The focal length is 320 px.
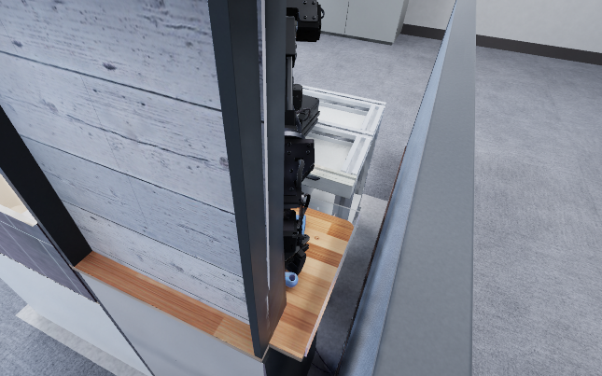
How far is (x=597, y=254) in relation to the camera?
4.353 ft

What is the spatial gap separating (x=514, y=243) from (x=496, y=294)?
0.309 metres

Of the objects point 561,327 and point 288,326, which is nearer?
point 288,326

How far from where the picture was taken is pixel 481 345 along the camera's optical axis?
101.0 centimetres

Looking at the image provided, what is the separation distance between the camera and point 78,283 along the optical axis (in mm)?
540

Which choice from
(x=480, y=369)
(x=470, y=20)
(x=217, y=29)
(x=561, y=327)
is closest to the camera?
(x=217, y=29)

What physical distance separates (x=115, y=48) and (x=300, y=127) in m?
0.263

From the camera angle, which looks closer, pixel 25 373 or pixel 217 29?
pixel 217 29

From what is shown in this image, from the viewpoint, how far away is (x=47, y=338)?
93.4cm

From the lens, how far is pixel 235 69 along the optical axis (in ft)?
0.536

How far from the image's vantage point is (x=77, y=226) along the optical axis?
47.9cm

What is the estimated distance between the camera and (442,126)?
419 millimetres

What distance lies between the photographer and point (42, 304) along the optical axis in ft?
2.772

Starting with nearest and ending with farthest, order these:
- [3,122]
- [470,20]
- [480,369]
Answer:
[3,122] → [470,20] → [480,369]

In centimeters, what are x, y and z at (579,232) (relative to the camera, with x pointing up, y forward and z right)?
(-19.6, 141.2, 120.7)

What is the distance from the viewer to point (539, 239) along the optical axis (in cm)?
136.9

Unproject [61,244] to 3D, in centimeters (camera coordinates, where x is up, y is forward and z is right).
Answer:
(-8.6, 46.4, -36.2)

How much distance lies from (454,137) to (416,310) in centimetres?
25.5

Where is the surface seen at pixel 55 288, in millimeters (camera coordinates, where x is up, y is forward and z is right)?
(-215, 652, -524)

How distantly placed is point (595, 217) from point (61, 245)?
1.991 meters

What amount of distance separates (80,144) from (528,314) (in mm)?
1362

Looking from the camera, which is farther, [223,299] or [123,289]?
[123,289]

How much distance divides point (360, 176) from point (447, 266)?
94.5cm
